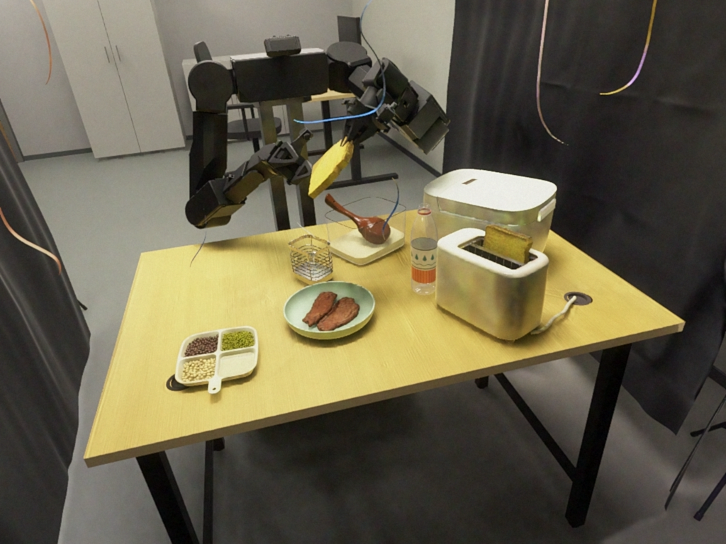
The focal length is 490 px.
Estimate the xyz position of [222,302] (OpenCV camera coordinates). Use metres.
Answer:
(-0.347, 0.076, 1.220)

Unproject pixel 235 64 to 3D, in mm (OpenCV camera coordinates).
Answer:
(-345, -564, 1341)

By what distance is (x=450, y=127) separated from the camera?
276.9 centimetres

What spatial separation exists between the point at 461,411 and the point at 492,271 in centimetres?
103.0

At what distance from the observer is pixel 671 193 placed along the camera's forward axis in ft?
4.496

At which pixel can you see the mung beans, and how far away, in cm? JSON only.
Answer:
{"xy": [237, 341], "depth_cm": 104.9}

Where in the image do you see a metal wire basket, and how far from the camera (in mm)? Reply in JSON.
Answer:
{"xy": [315, 276], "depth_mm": 1279}

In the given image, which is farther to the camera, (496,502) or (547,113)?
(547,113)

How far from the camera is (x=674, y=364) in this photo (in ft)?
4.634

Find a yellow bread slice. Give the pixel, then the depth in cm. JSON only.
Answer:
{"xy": [321, 178], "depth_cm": 103.2}

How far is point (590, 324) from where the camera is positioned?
41.65 inches

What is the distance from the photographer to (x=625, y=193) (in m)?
1.564

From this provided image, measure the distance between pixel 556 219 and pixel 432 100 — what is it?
3.086 ft

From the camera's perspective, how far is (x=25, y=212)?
190.3 cm

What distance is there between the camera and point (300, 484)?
1608 millimetres

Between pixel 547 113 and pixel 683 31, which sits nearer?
pixel 683 31

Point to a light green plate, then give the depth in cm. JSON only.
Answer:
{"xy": [360, 293], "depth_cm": 118.2}

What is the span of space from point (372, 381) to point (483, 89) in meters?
1.781

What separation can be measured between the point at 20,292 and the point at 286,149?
1.181 metres

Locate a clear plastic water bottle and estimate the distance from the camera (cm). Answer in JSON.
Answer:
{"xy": [419, 245], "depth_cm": 112.7}

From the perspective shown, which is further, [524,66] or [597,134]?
[524,66]

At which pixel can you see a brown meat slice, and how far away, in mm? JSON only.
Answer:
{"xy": [320, 307], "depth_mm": 1139}

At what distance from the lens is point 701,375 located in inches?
52.87
